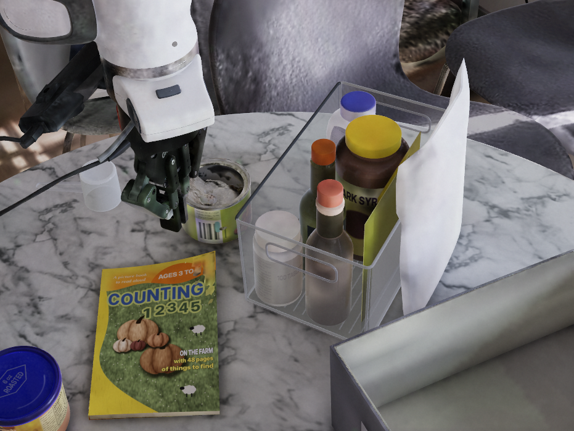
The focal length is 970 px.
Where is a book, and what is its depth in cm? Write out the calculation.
Location: (166, 319)
Edges: (95, 337), (217, 333)
Apparent size = sqrt((217 - 95)^2 + (337 - 333)^2) = 122 px
Real size: about 12.9 cm
Depth = focal length * real size / apparent size = 970 * 12.9 / 122 = 102.6 cm
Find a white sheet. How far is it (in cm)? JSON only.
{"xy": [439, 160], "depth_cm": 88.8}
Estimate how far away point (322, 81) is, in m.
1.683
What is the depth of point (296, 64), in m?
1.638
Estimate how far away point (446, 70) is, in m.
1.891
